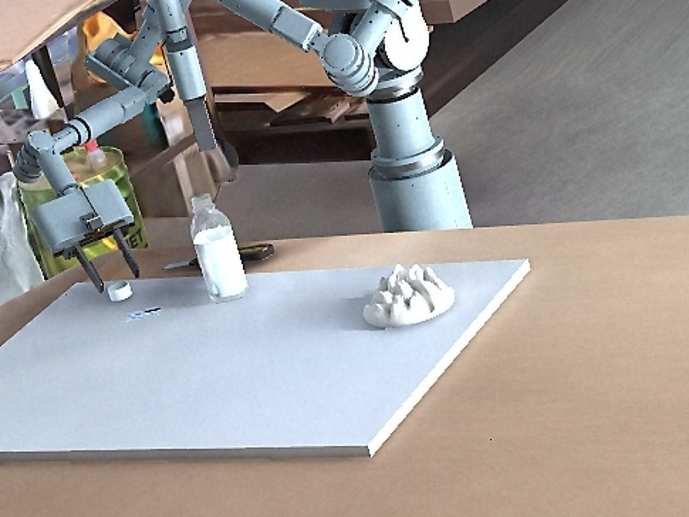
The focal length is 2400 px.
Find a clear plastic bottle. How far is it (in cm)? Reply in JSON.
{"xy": [219, 240], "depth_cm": 402.0}
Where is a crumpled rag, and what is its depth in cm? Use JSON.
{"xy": [407, 300], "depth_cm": 381.6}
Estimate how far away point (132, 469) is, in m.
3.579
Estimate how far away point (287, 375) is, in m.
3.724
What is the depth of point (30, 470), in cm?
365.7
